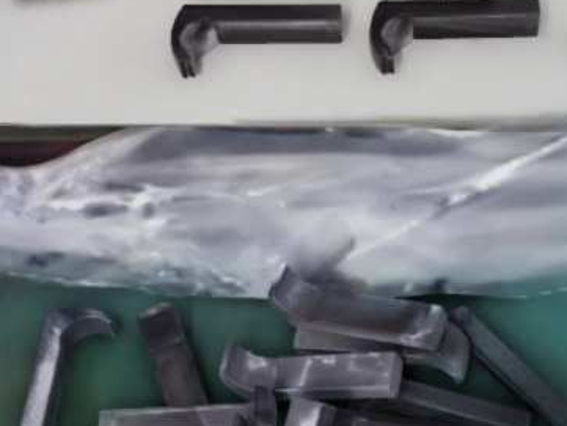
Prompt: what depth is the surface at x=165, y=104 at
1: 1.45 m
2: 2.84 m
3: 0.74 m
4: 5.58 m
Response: 3

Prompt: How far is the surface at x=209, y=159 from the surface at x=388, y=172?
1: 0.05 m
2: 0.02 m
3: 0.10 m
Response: 3

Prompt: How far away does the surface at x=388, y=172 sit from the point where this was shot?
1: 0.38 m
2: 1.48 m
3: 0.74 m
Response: 3

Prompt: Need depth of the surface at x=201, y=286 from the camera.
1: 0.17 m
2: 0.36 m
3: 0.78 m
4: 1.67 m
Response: 3

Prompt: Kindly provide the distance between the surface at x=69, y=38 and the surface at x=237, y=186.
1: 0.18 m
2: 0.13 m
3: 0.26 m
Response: 2

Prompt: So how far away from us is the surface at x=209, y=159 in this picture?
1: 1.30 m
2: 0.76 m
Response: 2

